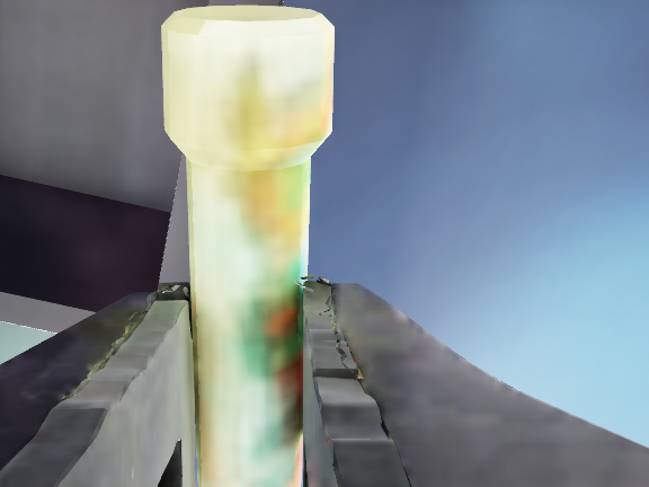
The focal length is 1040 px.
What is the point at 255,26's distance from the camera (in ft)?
0.238

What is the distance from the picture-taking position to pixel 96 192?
0.550 feet

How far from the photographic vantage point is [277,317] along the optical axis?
81mm

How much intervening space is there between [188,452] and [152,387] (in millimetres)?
22

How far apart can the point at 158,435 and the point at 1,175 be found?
0.367 feet

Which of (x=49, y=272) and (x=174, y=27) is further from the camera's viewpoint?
(x=49, y=272)

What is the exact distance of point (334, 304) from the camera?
0.250ft

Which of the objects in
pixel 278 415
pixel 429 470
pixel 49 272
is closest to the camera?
pixel 429 470

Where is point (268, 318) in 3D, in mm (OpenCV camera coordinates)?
(-4, 6, 81)

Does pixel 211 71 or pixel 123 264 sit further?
pixel 123 264

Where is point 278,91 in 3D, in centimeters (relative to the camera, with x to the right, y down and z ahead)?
(-0.3, -1.1, 7.4)

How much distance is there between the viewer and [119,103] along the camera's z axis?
158 millimetres

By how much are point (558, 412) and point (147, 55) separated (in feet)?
0.388

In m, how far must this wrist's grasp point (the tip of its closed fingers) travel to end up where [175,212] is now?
0.052

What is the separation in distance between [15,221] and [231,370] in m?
0.087

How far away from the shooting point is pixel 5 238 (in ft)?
0.509

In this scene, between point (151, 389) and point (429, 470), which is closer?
point (429, 470)

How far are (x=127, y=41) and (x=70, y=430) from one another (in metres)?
0.114

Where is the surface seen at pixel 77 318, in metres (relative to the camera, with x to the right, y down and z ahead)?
(-0.036, 0.011, 0.148)

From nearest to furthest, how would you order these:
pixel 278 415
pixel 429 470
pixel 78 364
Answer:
pixel 429 470 < pixel 78 364 < pixel 278 415

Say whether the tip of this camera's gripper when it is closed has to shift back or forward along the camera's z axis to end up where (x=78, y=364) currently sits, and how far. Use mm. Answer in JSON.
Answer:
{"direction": "back", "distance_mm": 29}

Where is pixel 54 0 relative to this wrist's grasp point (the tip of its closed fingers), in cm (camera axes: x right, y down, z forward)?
(-3.3, -4.4, 6.1)

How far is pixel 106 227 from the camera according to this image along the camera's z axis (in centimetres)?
16.3

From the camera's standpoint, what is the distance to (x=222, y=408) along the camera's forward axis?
8.4 cm

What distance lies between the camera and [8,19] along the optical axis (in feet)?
0.498
